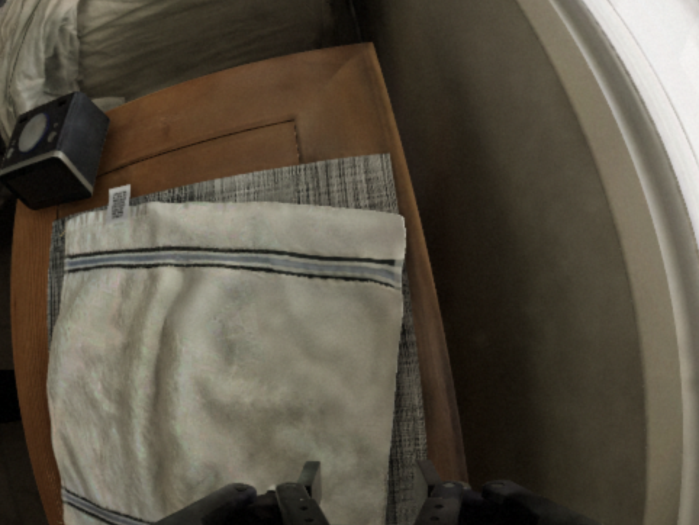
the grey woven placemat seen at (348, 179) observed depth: 28.3 centimetres.
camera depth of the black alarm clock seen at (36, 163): 23.6 centimetres.
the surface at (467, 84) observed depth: 32.1 centimetres.
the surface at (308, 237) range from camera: 26.7 centimetres.
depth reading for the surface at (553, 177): 21.1 centimetres.
